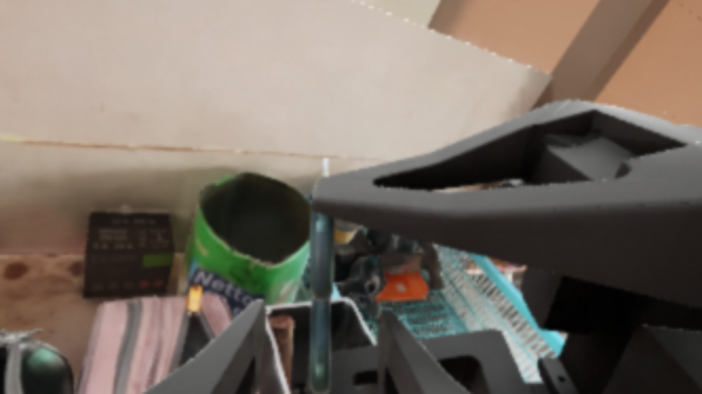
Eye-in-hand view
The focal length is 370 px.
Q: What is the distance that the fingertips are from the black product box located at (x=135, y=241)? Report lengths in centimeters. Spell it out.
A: Forty centimetres
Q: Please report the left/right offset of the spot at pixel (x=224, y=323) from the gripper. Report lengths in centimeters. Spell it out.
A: Left by nine centimetres
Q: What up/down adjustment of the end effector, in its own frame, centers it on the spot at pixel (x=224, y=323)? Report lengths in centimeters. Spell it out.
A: Down by fifteen centimetres
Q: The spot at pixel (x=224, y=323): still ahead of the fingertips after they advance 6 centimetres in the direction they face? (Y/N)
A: Y
